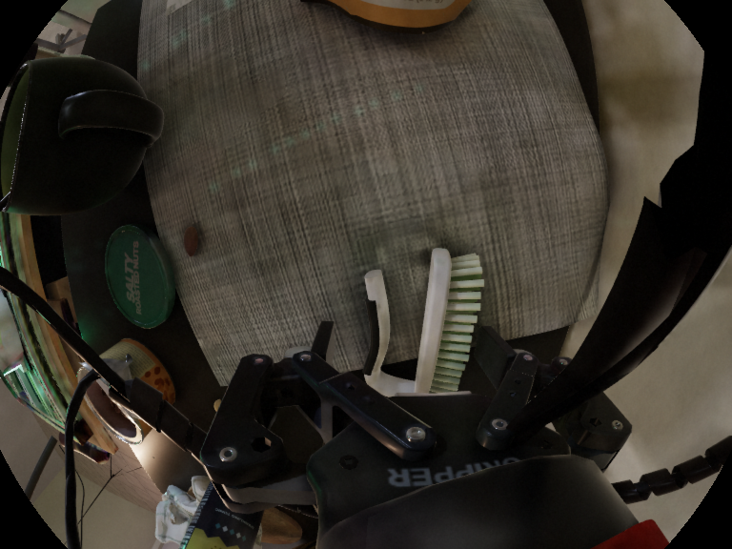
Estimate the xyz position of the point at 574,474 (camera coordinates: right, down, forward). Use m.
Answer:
(0.036, 0.034, 0.030)

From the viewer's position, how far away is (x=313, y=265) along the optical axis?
0.565 feet

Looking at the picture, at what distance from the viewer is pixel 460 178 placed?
0.156 m

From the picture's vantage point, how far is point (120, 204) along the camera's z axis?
0.537ft

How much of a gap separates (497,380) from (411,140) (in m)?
0.142

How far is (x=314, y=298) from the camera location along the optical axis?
17.8 centimetres

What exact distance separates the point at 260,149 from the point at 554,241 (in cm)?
20.4

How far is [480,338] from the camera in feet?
0.496

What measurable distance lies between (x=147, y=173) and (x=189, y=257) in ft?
0.250

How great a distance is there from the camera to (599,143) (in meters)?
0.137

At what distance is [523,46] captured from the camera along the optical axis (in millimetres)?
126

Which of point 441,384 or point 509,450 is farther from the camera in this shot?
point 441,384

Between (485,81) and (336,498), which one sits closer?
(336,498)

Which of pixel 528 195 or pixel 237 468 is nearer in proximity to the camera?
pixel 237 468

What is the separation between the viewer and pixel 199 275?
176 millimetres

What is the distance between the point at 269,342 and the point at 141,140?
16.8 centimetres

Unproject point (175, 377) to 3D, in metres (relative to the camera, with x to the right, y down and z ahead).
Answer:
(-0.177, 0.096, 0.206)

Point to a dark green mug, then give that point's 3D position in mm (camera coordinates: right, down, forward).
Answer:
(97, 146), at (-146, -70, 90)

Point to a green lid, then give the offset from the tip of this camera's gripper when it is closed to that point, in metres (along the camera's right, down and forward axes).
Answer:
(152,275), offset (-0.186, -0.033, 0.001)
